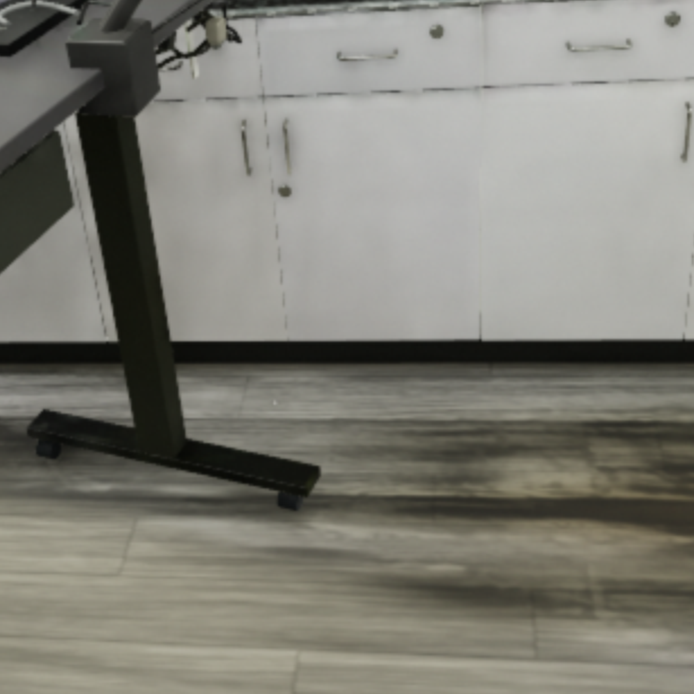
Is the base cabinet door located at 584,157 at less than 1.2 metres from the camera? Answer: no
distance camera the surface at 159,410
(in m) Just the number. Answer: 2.24
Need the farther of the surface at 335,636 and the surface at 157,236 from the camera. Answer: surface at 157,236
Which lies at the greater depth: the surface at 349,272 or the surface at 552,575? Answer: surface at 349,272
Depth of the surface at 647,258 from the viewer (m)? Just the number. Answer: 2.38
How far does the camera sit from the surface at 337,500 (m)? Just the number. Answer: 2.31
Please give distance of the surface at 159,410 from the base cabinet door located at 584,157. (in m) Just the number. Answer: 0.92
